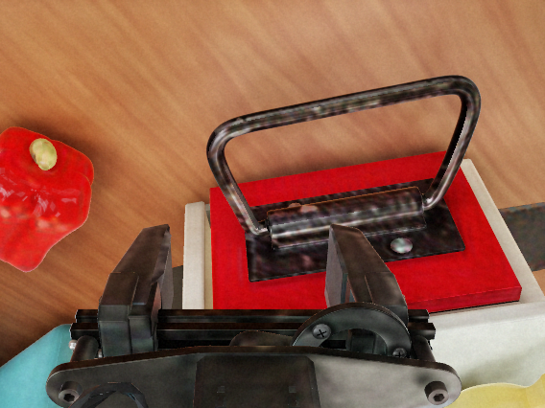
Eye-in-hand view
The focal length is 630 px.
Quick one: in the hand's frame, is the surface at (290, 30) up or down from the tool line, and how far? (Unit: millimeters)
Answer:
up by 61
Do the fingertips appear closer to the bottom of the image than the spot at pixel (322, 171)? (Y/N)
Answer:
Y
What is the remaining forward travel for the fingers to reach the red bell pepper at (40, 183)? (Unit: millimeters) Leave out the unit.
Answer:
47
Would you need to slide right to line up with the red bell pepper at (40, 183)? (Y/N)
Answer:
N
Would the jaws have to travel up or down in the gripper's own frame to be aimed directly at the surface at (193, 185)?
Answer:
down
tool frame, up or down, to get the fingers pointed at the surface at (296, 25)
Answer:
up
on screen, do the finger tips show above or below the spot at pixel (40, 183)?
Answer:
below
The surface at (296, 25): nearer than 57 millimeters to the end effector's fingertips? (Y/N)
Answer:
N
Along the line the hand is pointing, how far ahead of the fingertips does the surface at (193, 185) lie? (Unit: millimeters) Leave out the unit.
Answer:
91
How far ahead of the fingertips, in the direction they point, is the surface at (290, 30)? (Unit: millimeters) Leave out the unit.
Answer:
73
